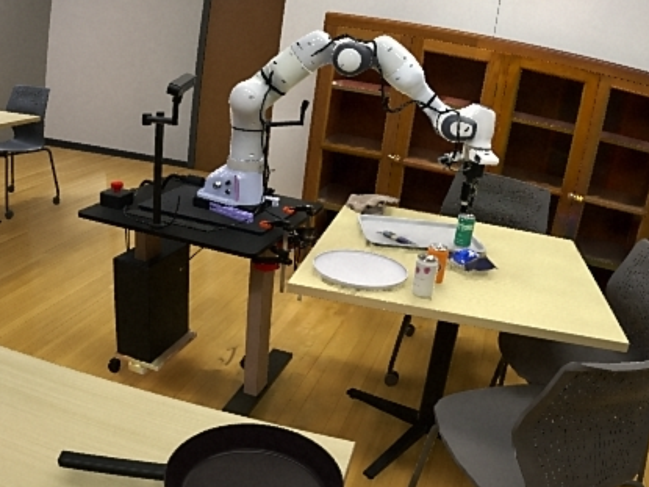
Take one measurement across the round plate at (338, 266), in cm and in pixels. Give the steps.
Real size: about 26.5 cm
Opposite edges: (313, 263), (407, 275)
Size in pixels = sqrt((407 - 313)^2 + (275 - 263)^2) = 95 px
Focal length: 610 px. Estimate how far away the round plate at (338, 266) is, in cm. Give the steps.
Depth = focal length * real size / size in pixels = 610 * 26.5 / 95 = 170.2 cm
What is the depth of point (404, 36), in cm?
273.0
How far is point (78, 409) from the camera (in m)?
0.90
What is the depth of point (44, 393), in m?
0.91
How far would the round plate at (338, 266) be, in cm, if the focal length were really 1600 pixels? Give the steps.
Depth = focal length * real size / size in pixels = 1600 * 26.5 / 95 = 446.3 cm
